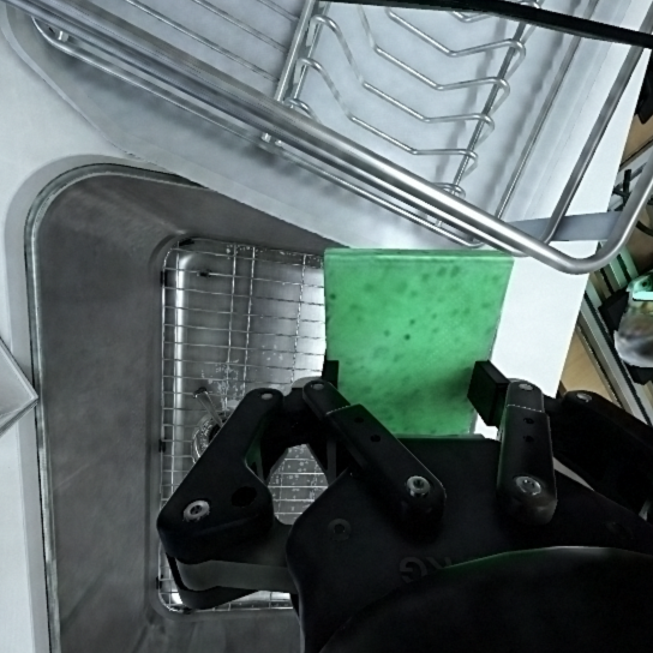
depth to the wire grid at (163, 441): 515 mm
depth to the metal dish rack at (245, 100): 139 mm
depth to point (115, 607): 441 mm
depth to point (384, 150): 268 mm
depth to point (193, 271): 480 mm
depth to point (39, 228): 279 mm
